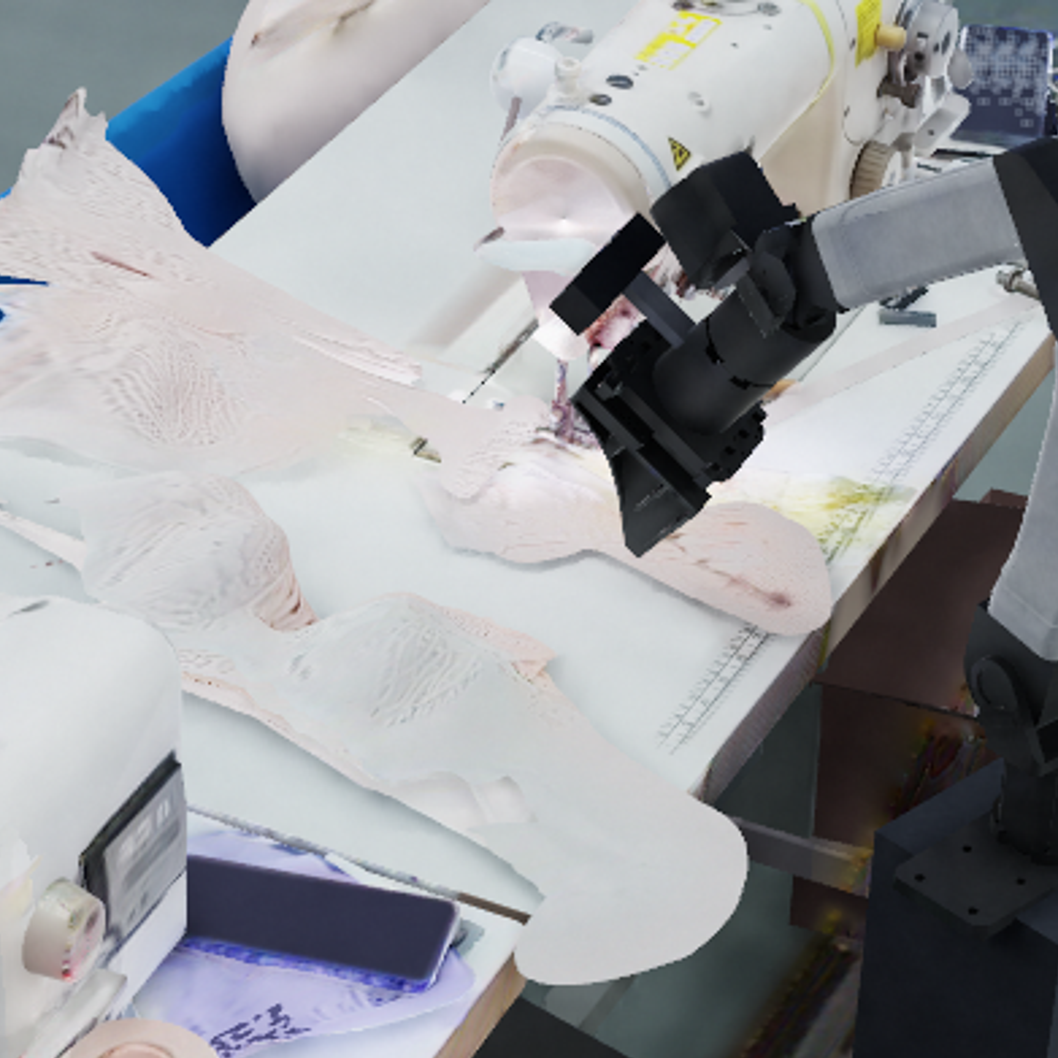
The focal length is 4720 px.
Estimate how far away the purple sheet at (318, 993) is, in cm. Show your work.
Physical span ≈ 18.2 cm
Edge pixels: (135, 1011), (475, 979)
Span in the image = √((475 − 135)² + (1011 − 979)²) = 342 px
Depth = focal length × physical span / span in the image = 4720 × 18.2 / 342 = 251.2 cm
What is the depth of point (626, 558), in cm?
287.8
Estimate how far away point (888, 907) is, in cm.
269.7
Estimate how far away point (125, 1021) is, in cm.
245.0
